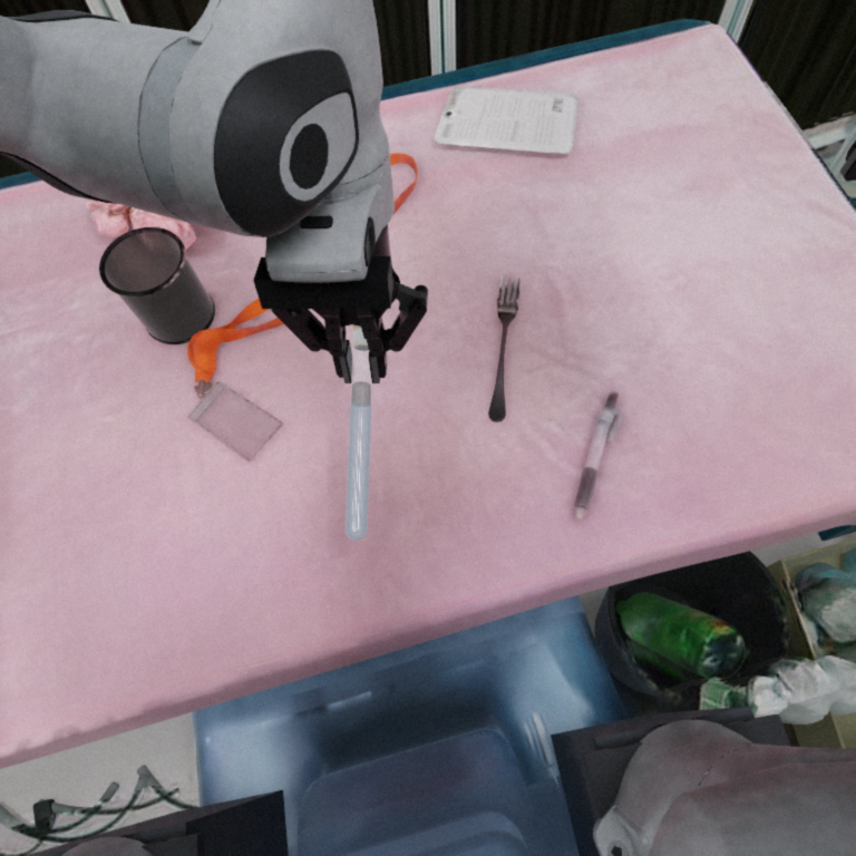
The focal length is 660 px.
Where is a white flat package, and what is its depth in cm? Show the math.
Pixel: (479, 127)
Opposite edges: (442, 113), (576, 124)
Size in pixels = √((576 - 442)² + (124 - 113)²) = 134 px
True size ≈ 17.7 cm
Depth = focal length · true size / size in pixels = 660 · 17.7 / 134 = 87.2 cm
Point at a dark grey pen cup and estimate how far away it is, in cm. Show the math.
Pixel: (134, 268)
Opposite edges: (131, 310), (188, 259)
Size in pixels = √((188 - 131)² + (310 - 259)²) = 76 px
True size ≈ 8.3 cm
Depth = focal length · true size / size in pixels = 660 · 8.3 / 76 = 72.1 cm
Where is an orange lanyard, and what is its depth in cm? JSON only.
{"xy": [216, 409], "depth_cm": 72.1}
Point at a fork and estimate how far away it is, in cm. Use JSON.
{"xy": [496, 404], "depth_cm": 70.6}
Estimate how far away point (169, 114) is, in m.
0.313
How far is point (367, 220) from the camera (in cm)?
42.5
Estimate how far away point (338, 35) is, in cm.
35.6
